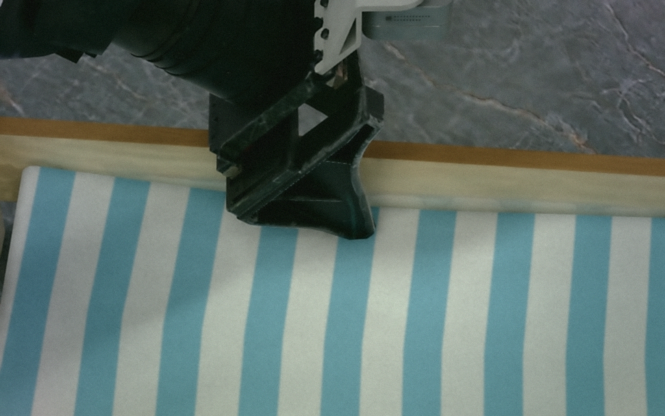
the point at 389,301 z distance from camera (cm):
121
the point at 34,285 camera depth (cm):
119
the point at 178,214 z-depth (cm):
122
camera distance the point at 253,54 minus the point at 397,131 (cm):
-25
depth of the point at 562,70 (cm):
141
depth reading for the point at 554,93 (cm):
140
